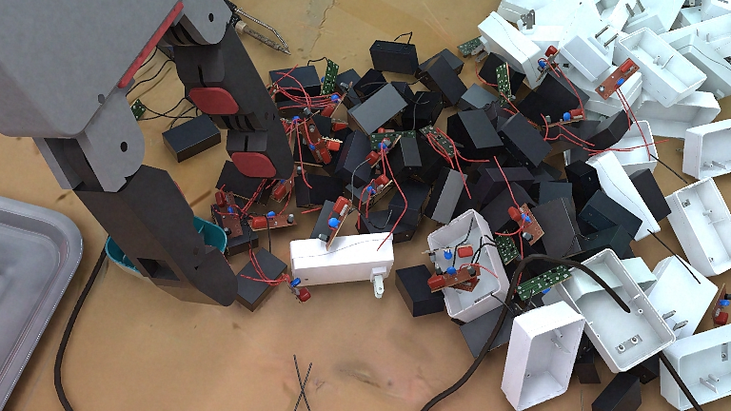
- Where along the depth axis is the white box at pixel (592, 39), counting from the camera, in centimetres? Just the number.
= 65.2
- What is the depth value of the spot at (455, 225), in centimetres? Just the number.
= 59.2
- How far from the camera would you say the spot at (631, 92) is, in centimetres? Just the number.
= 68.0
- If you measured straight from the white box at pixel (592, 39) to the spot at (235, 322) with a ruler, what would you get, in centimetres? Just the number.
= 43.4
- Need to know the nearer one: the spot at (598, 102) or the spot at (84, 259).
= spot at (84, 259)
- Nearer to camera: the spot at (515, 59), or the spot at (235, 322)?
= spot at (235, 322)
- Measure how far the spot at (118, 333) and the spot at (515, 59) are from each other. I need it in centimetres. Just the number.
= 46.6
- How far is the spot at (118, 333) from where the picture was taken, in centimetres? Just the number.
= 54.5
